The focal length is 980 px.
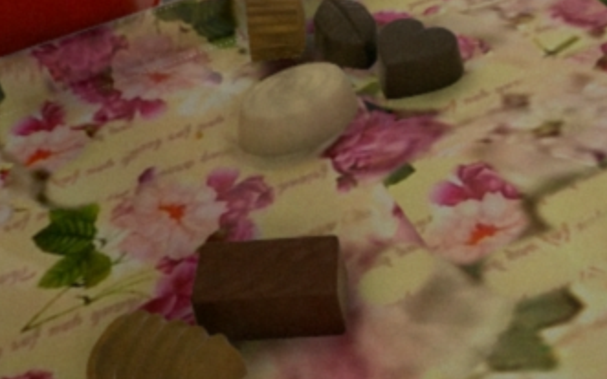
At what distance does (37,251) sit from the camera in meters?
0.270

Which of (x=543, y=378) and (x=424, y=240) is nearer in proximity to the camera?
(x=543, y=378)

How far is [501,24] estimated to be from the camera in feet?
1.035

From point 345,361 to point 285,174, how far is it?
0.068m

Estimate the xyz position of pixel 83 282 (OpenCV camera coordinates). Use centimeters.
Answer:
(-5.8, 2.4, 25.9)

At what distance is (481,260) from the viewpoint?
244 millimetres

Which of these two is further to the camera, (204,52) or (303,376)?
(204,52)

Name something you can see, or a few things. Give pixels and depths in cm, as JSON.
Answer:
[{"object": "white swirl chocolate", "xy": [329, 105], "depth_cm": 28.2}, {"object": "small fluted caramel chocolate", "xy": [266, 30], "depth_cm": 30.5}, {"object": "caramel ridged chocolate", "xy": [158, 372], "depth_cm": 21.4}, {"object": "dark heart chocolate", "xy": [431, 66], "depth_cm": 29.0}, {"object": "dark rectangular chocolate", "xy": [241, 286], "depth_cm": 23.1}]

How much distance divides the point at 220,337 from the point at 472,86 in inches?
4.75

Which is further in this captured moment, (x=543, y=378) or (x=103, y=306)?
(x=103, y=306)

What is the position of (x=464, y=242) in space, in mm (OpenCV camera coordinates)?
(41, 14, 249)

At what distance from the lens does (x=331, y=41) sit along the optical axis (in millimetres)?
308

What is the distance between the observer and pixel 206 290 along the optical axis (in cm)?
23.1

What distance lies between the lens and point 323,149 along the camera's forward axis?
0.930 feet

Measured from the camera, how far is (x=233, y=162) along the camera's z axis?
0.285 m

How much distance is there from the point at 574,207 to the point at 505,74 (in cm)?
6.1

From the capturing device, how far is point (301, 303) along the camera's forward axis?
0.227 m

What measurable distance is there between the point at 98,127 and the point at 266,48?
58 mm
